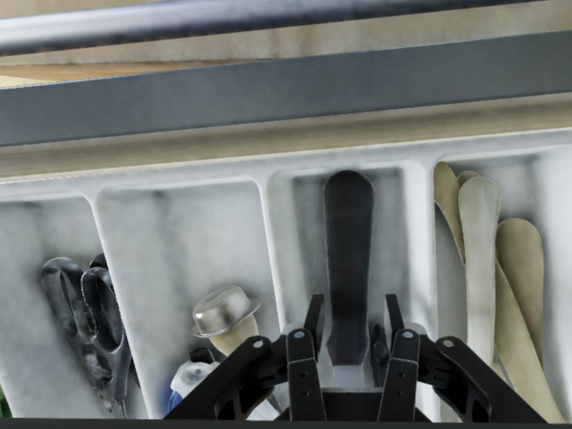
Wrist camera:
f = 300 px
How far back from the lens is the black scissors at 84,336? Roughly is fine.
0.26 meters
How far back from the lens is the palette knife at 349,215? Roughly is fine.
0.19 meters
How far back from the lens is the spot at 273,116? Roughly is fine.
0.10 meters
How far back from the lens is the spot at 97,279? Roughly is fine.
0.25 meters
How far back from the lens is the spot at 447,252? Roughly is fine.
0.20 meters
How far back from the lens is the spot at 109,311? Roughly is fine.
0.25 meters
